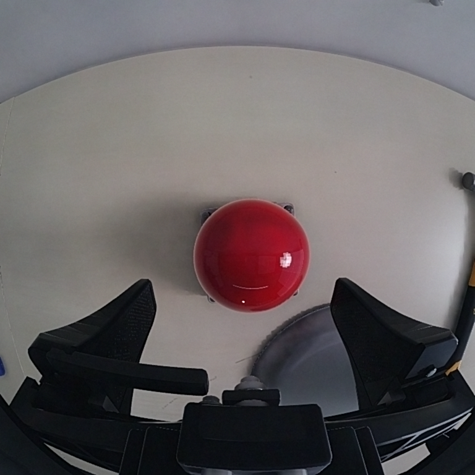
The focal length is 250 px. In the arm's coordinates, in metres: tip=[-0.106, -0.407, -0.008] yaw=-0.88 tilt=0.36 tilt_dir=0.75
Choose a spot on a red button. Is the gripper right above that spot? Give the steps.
Red button: at (241, 245)
Spot straight below the gripper: (244, 281)
Error right in the image ~ -0.002 m
Error up in the image ~ 0.024 m
Image right, in the arm's axes = (cos(yaw), sin(yaw)) = (cos(-0.88), sin(-0.88)) = (0.637, -0.771)
Image up, in the arm's axes = (-sin(yaw), cos(yaw)) = (0.771, 0.637)
Move = error right * image right + error up * image up = -0.002 * (0.637, -0.771) + 0.024 * (0.771, 0.637) = (0.017, 0.017) m
New position = tip + move = (-0.106, -0.407) + (0.017, 0.017) = (-0.089, -0.390) m
Length of the move = sqrt(0.017**2 + 0.017**2) = 0.024 m
Lined up (within 0.02 m)? 0.024 >= 0.02, so no
